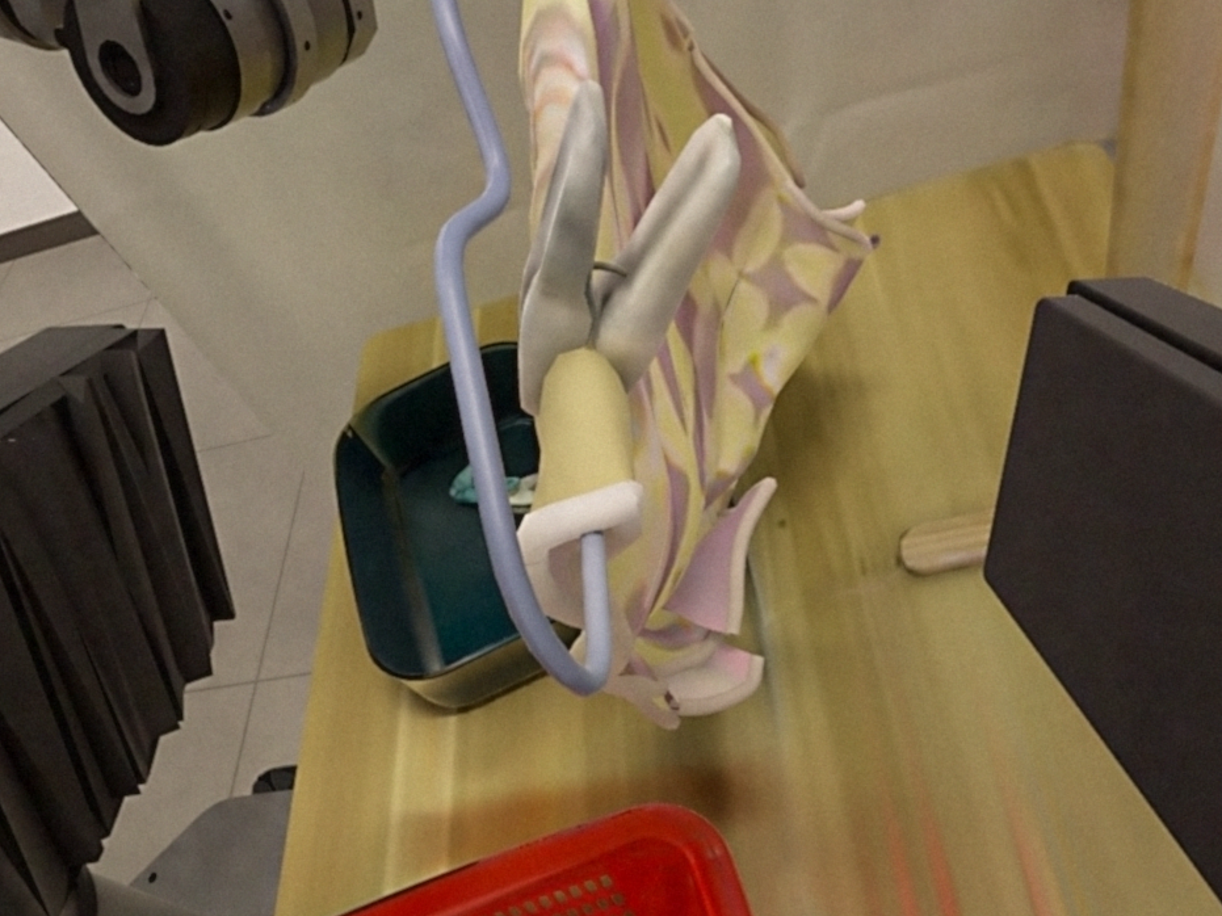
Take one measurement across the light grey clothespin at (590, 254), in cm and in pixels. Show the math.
Physical size ≈ 2.6 cm
Opposite edges: (534, 239), (690, 282)
Size in pixels = sqrt((690 - 534)^2 + (282 - 239)^2) = 162 px
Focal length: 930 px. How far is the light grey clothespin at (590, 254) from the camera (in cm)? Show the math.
Depth = focal length * physical size / size in pixels = 930 * 2.6 / 162 = 14.9 cm
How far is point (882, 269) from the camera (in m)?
0.682
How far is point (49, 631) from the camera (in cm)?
5.9
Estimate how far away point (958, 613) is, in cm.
52.2
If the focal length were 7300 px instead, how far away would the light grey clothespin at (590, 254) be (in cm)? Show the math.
Depth = focal length * physical size / size in pixels = 7300 * 2.6 / 162 = 117.2 cm
